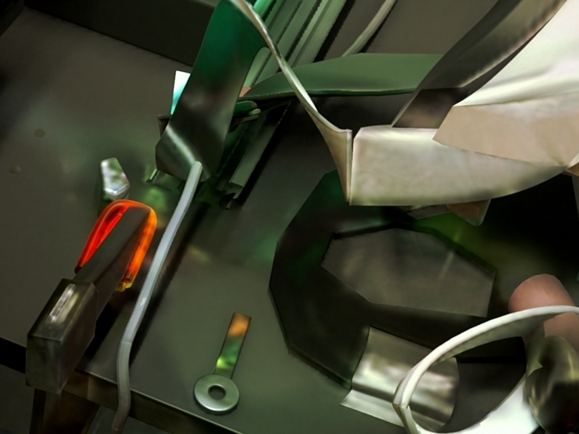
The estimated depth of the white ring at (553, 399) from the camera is 78.4 centimeters.
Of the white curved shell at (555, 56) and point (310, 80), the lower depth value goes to the white curved shell at (555, 56).
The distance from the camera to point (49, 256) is 83.0 centimeters.
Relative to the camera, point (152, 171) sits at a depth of 87.3 centimeters.
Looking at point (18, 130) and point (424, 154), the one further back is point (18, 130).
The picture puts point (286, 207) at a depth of 87.5 centimeters.
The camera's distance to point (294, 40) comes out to 92.9 centimeters.
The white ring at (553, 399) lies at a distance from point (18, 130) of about 27.5 centimeters.
